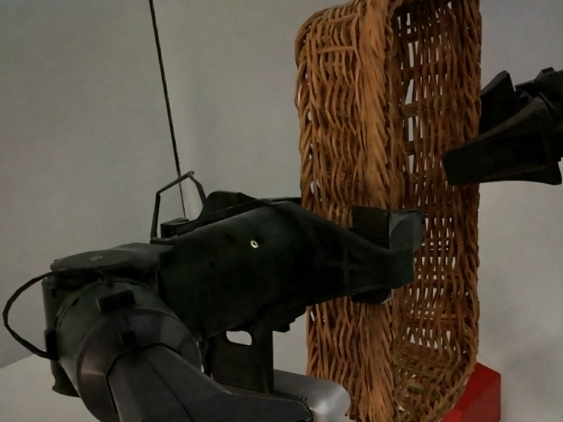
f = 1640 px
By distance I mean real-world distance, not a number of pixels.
Q: Length of the straight line joining the point at (432, 267) and the point at (477, 64)?
A: 0.14 m
Q: How far is the point at (39, 346) from the point at (51, 239)?
A: 0.10 m
Q: Of the point at (39, 346) and the point at (477, 64), which one is farther from the camera?
A: The point at (39, 346)
Q: Can you measure the point at (342, 153) to the point at (556, 206)?
A: 0.50 m
Q: Say the depth of the point at (51, 239).
A: 1.29 m
Q: From the camera, how far is the point at (25, 334)?
A: 1.32 m
Q: Is the point at (342, 153) out past 2.2 m from the camera? Answer yes or no.
A: No
